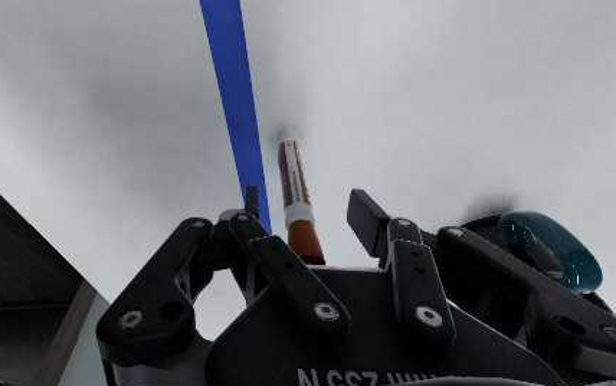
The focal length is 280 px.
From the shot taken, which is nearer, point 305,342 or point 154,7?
point 305,342

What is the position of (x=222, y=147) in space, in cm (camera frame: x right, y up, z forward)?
(-7.7, 3.9, 21.8)

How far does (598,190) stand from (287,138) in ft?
1.00

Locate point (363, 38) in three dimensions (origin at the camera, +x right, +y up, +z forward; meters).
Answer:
(0.030, 0.100, 0.181)

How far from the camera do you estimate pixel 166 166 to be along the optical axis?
0.22 meters

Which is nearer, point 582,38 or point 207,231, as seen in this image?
point 207,231

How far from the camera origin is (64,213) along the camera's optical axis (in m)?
0.24

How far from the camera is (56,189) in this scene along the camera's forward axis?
0.705 feet

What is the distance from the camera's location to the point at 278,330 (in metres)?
0.07

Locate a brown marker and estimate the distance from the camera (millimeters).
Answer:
(294, 189), 167 millimeters

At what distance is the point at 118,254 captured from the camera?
29.5 centimetres

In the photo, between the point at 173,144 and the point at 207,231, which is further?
the point at 173,144

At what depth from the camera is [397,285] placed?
0.09 m

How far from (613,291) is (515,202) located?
0.29 metres

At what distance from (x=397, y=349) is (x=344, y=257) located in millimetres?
284

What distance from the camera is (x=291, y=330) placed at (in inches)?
2.93

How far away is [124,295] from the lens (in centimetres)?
6.8

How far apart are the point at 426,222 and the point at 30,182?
0.40 metres
